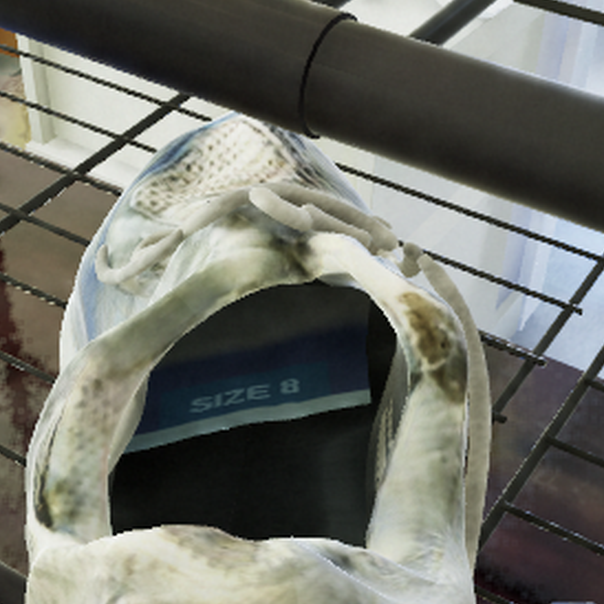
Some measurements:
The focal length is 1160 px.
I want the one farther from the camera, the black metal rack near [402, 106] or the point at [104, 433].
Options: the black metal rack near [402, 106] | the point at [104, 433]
the point at [104, 433]
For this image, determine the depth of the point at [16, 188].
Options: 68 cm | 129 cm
68 cm
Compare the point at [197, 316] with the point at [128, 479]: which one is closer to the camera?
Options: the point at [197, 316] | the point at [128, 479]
the point at [197, 316]
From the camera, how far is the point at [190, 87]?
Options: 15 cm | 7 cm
15 cm
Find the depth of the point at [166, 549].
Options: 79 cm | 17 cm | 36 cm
17 cm
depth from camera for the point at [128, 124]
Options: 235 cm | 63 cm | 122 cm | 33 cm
122 cm
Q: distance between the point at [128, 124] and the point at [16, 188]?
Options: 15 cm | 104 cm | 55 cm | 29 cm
55 cm
